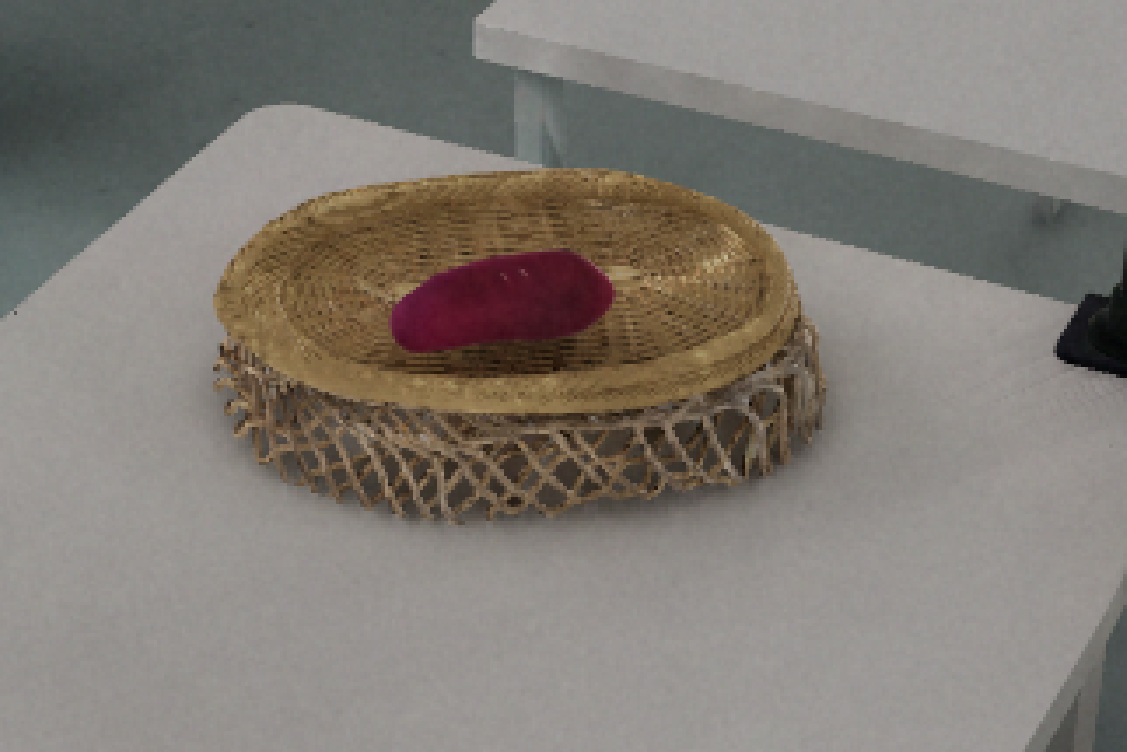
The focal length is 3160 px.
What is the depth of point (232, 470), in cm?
159.0
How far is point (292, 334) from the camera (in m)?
1.58
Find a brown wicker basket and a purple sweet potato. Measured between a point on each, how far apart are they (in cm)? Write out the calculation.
Brown wicker basket: at (295, 313), depth ≈ 160.1 cm
Purple sweet potato: at (554, 295), depth ≈ 153.6 cm
Difference in the image plane ≈ 12.5 cm
Depth difference = 160.1 - 153.6 = 6.5 cm
Distance = √(difference in the image plane² + depth difference²) = √(12.5² + 6.5²) = 14.1 cm
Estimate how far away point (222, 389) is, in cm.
165.2
